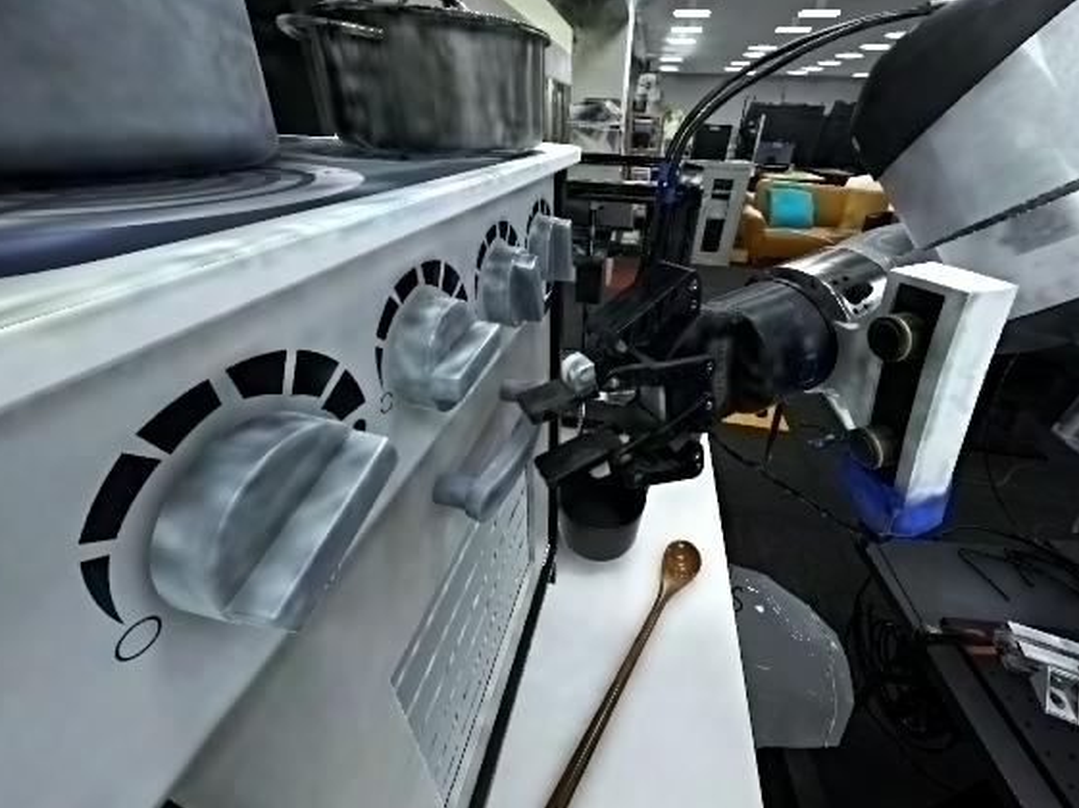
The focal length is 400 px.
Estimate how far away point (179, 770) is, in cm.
8.2
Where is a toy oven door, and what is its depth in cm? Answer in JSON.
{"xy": [339, 776], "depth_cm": 13.9}
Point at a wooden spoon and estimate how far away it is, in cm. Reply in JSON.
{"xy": [674, 578], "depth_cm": 53.6}
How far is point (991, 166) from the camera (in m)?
0.19
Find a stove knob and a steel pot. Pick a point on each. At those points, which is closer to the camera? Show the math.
Stove knob: at (249, 497), depth ≈ 7.2 cm
Steel pot: at (391, 85), depth ≈ 17.0 cm
Depths: 7.2 < 17.0
Closer: stove knob
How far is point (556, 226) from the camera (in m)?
0.26
